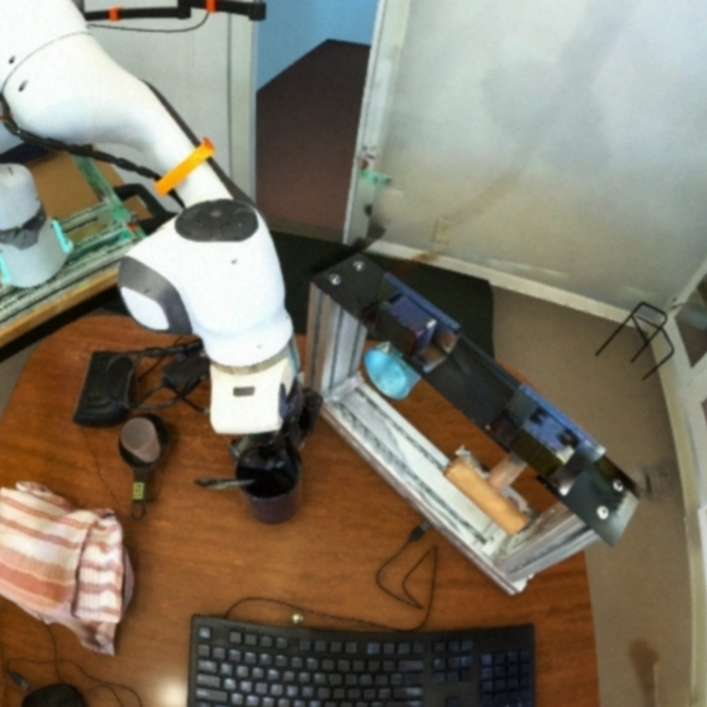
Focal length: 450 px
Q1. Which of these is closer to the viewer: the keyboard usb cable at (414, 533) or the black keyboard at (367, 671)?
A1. black keyboard

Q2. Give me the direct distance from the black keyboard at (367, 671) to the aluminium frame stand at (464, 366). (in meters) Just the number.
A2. 0.395

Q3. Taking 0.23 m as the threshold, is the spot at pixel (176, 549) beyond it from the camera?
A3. yep

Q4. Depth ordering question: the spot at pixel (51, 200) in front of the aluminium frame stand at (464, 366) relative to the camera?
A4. nope

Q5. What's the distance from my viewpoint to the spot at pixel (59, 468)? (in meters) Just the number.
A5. 0.590

